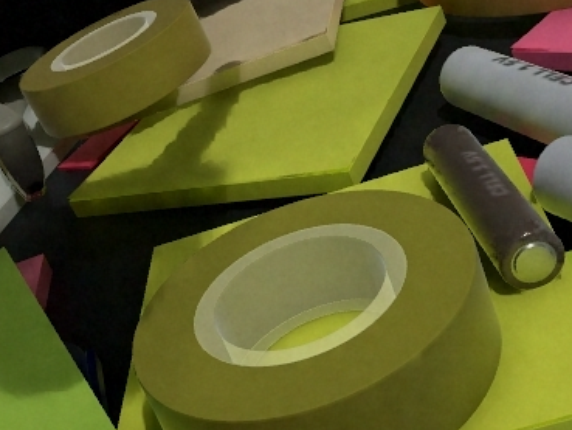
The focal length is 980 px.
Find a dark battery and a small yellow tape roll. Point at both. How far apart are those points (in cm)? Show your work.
Dark battery: at (461, 169), depth ≈ 17.0 cm
Small yellow tape roll: at (444, 368), depth ≈ 12.6 cm
Difference across the image ≈ 2.6 cm
Depth difference = 17.0 - 12.6 = 4.4 cm
Distance = √(difference across the image² + depth difference²) = √(2.6² + 4.4²) = 5.1 cm
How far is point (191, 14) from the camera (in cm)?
26.7
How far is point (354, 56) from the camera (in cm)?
24.9
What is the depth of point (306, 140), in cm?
21.8
